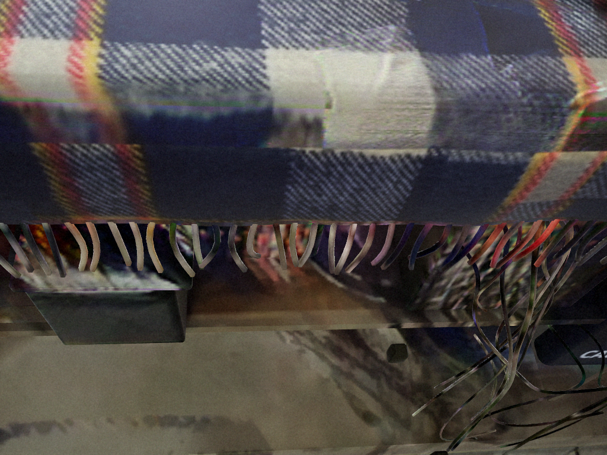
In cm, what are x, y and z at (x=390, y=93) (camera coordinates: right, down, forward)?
(3.7, -5.6, 23.6)

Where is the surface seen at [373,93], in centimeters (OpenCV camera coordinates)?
(2.9, -5.6, 23.5)

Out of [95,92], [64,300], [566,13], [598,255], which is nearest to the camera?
[95,92]

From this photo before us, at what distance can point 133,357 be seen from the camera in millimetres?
1046

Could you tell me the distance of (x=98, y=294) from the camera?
0.501 metres

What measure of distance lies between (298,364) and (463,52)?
89.2cm

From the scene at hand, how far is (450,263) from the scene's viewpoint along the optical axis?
1.163ft

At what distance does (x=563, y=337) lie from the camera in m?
0.771

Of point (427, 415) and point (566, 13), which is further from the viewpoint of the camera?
point (427, 415)

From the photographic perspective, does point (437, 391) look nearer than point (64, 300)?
No

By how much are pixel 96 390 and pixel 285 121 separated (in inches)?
36.07

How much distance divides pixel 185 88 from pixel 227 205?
7.5 cm

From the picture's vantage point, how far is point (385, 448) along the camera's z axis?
103.4 centimetres

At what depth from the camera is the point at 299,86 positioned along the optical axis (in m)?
0.231

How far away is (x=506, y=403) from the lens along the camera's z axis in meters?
1.075

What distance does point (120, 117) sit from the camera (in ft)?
0.758

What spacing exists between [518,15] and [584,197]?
0.104 metres
